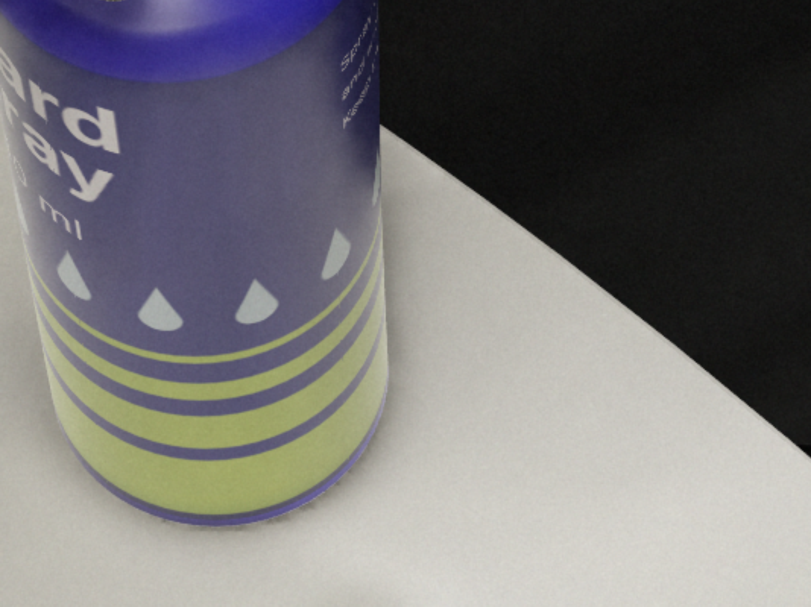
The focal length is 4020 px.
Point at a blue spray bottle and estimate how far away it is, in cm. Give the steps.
Position in the image: (131, 217)
Opposite edges: (16, 208), (381, 199)
Apparent size = √((381 − 16)² + (208 − 199)²) = 365 px
Real size ≈ 4.9 cm
Depth = focal length × real size ÷ apparent size = 4020 × 4.9 ÷ 365 = 54.0 cm
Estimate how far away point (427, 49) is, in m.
1.484
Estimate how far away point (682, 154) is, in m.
1.467
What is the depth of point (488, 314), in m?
0.621
